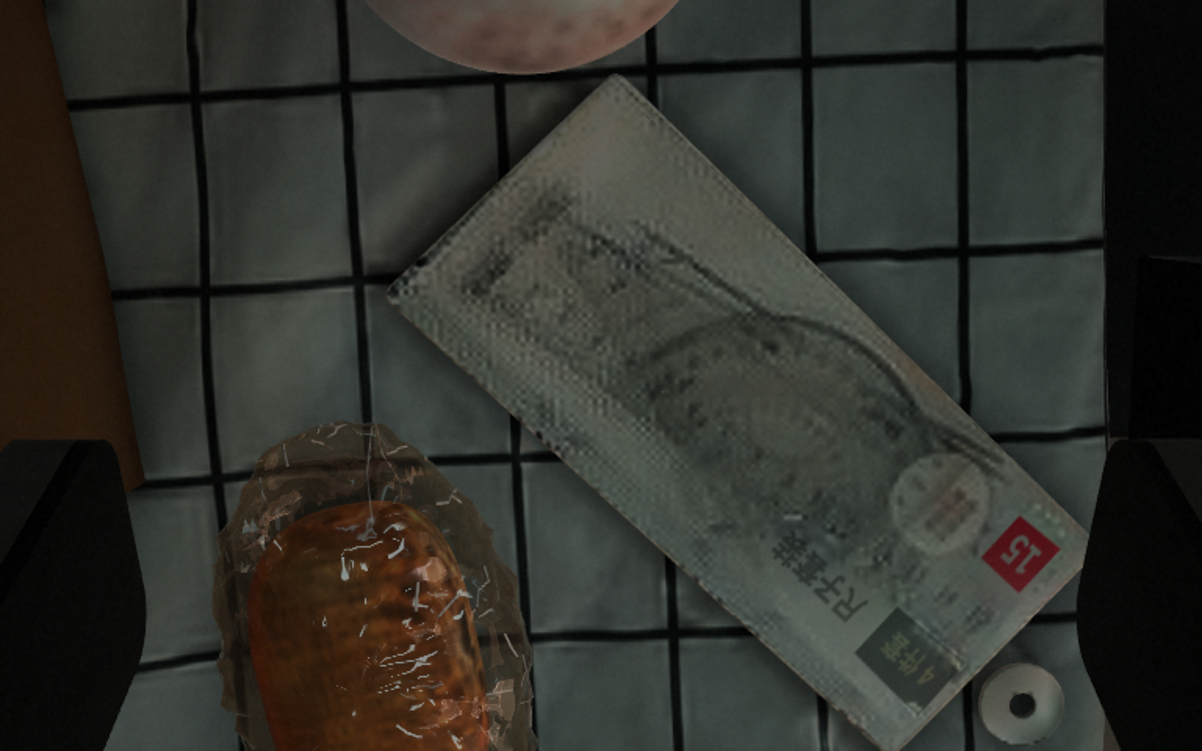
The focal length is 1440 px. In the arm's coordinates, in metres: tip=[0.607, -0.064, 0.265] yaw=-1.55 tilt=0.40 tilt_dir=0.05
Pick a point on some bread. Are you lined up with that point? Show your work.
Bread: pixel (343, 598)
Going straight down, the gripper lands at: (616, 297)
Offset right in the picture ≈ -0.063 m
Offset up in the picture ≈ -0.067 m
Picture right, in the arm's axes = (cos(yaw), sin(yaw)) = (cos(-1.55), sin(-1.55)) = (0.021, -1.000)
Picture up, in the arm's axes = (-sin(yaw), cos(yaw)) = (1.000, 0.021)
Move = offset right × picture right + offset up × picture up = -0.063 × (0.021, -1.000) + (-0.067) × (1.000, 0.021) = (-0.068, 0.062) m
Goal = tip + move = (0.607, -0.064) + (-0.068, 0.062) = (0.539, -0.002) m
Distance to move = √((-0.068)² + 0.062²) = 0.092 m
Lined up (within 0.02 m)? 0.092 ≥ 0.02, so no
